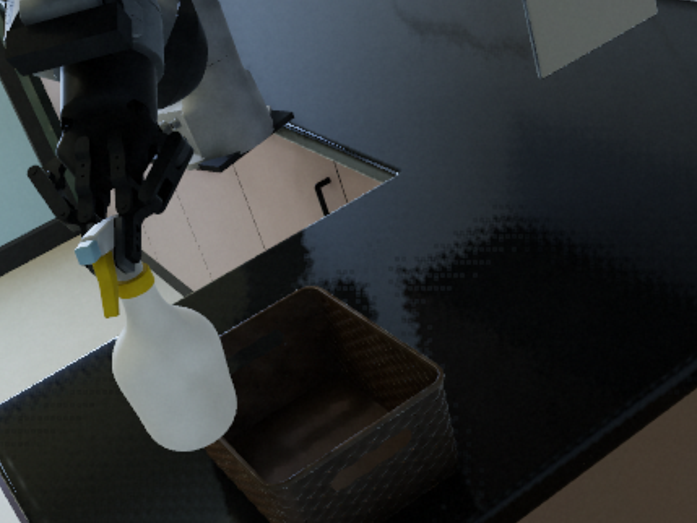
Of the brown plastic basket near (x=327, y=432) and the white spray bottle near (x=177, y=389), which lies nearer to the camera?
Answer: The white spray bottle, by the look of it.
Distance of the spot at (x=142, y=437) from the lens? A rough figure will do.
Answer: Its depth is about 1.14 meters.
Say the depth of the spot at (x=306, y=246). A rough figure will do.
Answer: Looks like 1.38 meters.
Of the spot at (x=437, y=64) and the spot at (x=189, y=317), which is a longer way from the camera?
Answer: The spot at (x=437, y=64) is more distant.
Tell me the distance from the viewpoint to the spot at (x=168, y=466). A rough figure will do.
Answer: 1.09 meters or so.
Report the point-to-point distance between the brown plastic basket near (x=327, y=432) and the white spray bottle near (x=177, y=389). A rough figure will do.
Answer: They're about 0.26 meters apart.
I want to know how far the spot at (x=306, y=246) is from the spot at (x=437, y=64). A rough figure will do.
Answer: 0.52 meters
I need to know if the spot at (x=510, y=83) is closer than 0.8 meters to the camera. Return a boolean.
Answer: False
